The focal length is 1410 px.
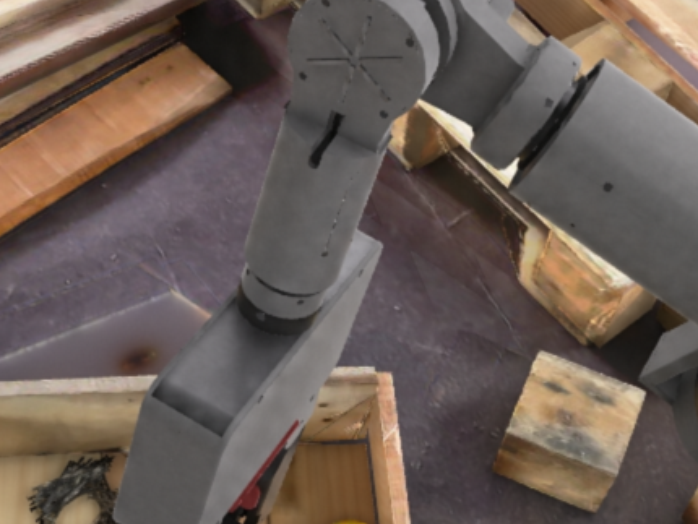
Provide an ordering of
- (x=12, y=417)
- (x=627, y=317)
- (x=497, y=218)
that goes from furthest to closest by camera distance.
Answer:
1. (x=497, y=218)
2. (x=627, y=317)
3. (x=12, y=417)

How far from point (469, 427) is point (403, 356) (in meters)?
0.090

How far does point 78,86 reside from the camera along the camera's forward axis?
139.2 cm

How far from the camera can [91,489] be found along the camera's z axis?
1.107 m

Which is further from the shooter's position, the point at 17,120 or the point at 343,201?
the point at 17,120

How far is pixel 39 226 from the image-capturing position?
1.295 meters

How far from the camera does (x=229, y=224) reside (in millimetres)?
1319

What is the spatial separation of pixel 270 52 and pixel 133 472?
0.840 m

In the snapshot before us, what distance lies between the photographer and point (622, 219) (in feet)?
1.965

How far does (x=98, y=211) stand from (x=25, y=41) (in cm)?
20.5

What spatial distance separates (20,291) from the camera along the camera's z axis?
4.099ft

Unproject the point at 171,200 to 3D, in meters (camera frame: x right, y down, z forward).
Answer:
(-0.167, -0.058, 1.329)

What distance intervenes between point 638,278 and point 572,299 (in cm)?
65.8

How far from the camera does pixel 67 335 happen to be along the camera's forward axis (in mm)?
1227

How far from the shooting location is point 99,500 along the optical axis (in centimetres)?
109.9

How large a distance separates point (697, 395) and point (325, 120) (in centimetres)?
25.0

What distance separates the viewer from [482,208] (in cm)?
136.3

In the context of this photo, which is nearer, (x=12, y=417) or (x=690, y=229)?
(x=690, y=229)

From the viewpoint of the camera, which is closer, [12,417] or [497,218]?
[12,417]

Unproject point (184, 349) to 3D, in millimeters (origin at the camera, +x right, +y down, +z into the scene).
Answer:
(-78, 42, 668)

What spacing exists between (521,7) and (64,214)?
562 millimetres

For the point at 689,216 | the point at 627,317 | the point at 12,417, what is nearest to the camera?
the point at 689,216

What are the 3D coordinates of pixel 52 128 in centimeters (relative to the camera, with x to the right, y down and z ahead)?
(-28.3, -12.7, 134.8)
